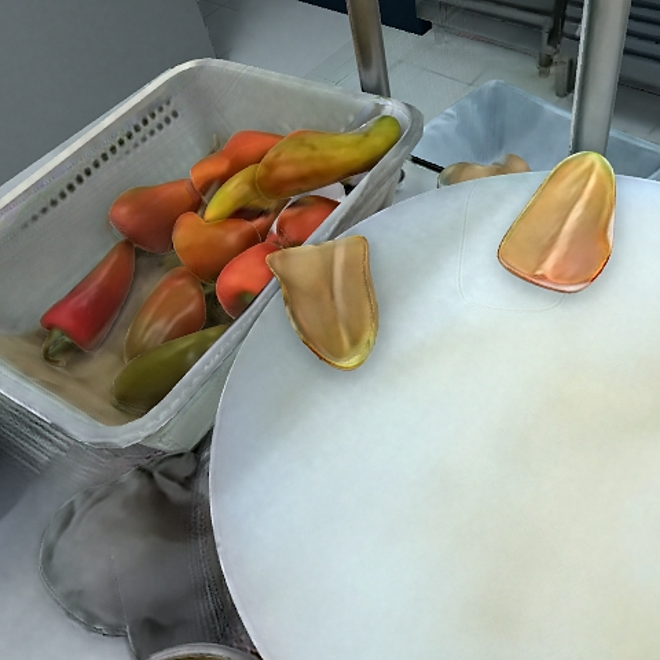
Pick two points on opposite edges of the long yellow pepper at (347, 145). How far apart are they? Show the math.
Physical size ≈ 12.8 cm
Endpoints: (255, 177), (401, 128)
Size in pixels = sqrt((401 - 255)^2 + (177 - 128)^2) = 154 px
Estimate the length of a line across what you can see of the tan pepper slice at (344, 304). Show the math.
Physical size ≈ 5.3 cm
Endpoints: (287, 315), (376, 298)
Size in pixels = sqrt((376 - 287)^2 + (315 - 298)^2) = 91 px
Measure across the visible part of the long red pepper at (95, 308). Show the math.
Physical size ≈ 4.4 cm
Endpoints: (74, 286), (111, 325)
Size in pixels = sqrt((111 - 74)^2 + (325 - 286)^2) = 54 px
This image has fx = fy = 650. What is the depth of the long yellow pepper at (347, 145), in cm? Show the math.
Depth = focal length * physical size / size in pixels = 650 * 12.8 / 154 = 54.0 cm
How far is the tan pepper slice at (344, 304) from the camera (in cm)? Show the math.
Depth = focal length * physical size / size in pixels = 650 * 5.3 / 91 = 37.9 cm
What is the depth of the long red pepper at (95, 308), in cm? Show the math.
Depth = focal length * physical size / size in pixels = 650 * 4.4 / 54 = 53.0 cm
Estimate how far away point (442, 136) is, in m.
1.045
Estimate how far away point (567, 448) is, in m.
0.319
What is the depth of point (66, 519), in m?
0.434
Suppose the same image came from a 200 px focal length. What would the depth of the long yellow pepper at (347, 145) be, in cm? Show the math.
Depth = focal length * physical size / size in pixels = 200 * 12.8 / 154 = 16.6 cm
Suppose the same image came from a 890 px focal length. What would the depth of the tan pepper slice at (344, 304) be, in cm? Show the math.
Depth = focal length * physical size / size in pixels = 890 * 5.3 / 91 = 51.8 cm
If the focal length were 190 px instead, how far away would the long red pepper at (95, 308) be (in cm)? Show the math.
Depth = focal length * physical size / size in pixels = 190 * 4.4 / 54 = 15.5 cm
